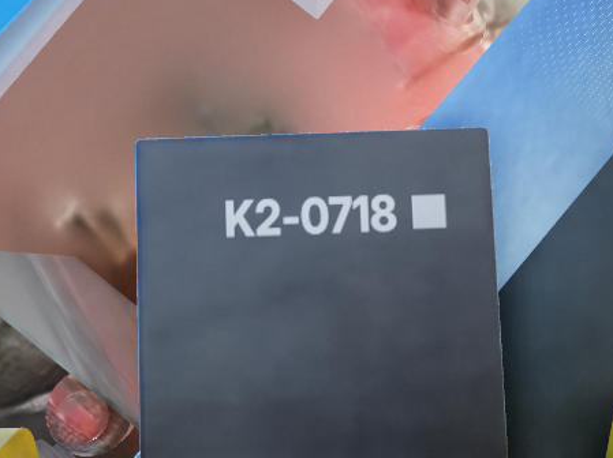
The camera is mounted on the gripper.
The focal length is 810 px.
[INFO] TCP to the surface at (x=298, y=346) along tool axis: 1.0 cm
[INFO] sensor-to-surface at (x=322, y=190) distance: 10.0 cm
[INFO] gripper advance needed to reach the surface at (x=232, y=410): 0.6 cm
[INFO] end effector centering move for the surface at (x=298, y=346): left by 0.3 cm, then up by 0.7 cm
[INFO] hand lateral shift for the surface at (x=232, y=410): left by 1.1 cm
